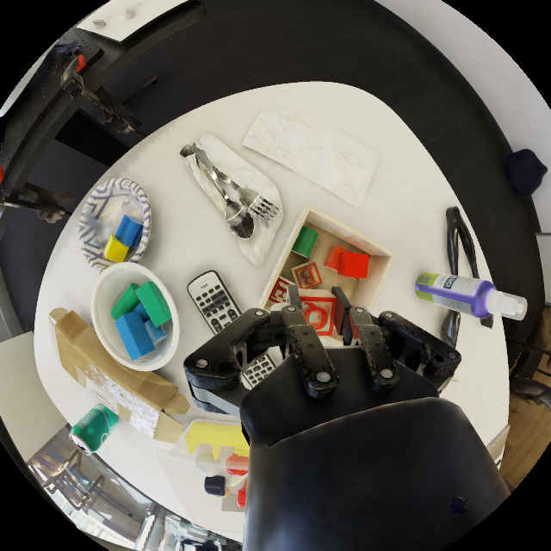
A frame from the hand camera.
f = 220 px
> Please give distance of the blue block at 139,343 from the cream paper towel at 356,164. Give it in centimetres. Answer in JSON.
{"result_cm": 40.6}
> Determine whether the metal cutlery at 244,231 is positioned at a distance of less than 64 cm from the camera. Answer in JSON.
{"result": true}
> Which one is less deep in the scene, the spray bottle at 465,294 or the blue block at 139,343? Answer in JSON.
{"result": "spray bottle"}
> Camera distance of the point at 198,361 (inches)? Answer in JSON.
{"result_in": 3.1}
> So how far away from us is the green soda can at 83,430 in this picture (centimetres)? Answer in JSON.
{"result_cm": 22.0}
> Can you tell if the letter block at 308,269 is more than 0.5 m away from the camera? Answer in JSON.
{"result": false}
